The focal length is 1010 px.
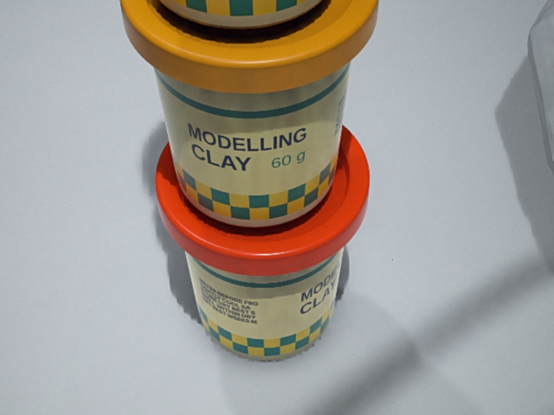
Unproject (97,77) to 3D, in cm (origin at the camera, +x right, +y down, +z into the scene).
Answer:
(-6.1, -4.4, 34.1)

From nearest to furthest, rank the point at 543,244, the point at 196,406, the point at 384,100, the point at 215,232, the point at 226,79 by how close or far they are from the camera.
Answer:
the point at 226,79 < the point at 215,232 < the point at 196,406 < the point at 543,244 < the point at 384,100

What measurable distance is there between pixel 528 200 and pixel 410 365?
0.230 feet

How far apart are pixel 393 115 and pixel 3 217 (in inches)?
4.99

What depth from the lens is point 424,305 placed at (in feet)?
0.92

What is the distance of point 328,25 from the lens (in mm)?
187

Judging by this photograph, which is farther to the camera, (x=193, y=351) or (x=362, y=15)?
(x=193, y=351)

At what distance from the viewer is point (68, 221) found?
0.988ft

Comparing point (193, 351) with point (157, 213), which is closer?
point (193, 351)

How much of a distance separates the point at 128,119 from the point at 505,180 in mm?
121

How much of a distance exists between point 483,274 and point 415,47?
0.320 feet

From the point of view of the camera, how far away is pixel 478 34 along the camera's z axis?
0.35m

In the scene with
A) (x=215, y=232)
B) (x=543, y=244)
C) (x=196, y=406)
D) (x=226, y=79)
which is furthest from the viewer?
(x=543, y=244)

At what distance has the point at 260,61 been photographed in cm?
18.0

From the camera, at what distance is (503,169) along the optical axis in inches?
12.35

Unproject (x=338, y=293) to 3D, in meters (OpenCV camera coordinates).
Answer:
(0.017, 0.024, 0.284)

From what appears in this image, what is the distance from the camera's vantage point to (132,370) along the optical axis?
26.8cm

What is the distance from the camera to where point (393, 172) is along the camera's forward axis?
31.3 cm

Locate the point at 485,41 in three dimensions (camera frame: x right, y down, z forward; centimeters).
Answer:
(7.2, -5.8, 35.2)

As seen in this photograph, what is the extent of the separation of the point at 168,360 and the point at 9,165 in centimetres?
8.9

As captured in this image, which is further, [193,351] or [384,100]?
[384,100]

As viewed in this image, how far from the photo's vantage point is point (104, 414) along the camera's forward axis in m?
0.26

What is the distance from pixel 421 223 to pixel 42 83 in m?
0.14
